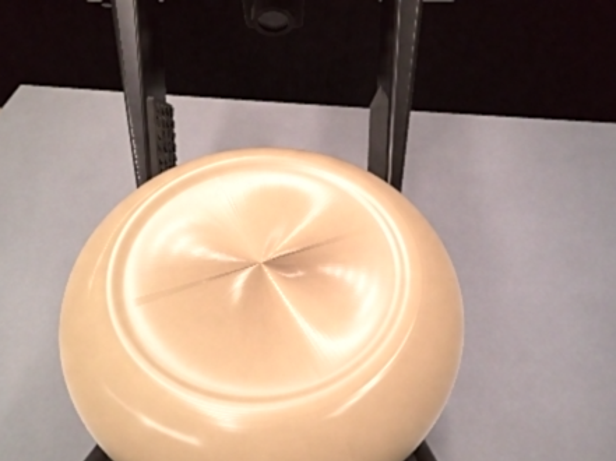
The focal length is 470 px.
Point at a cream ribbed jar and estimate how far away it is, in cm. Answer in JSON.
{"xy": [235, 268], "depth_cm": 11.2}
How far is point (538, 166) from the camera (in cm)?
28.4
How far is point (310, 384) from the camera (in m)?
0.095
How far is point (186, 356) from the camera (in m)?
0.099
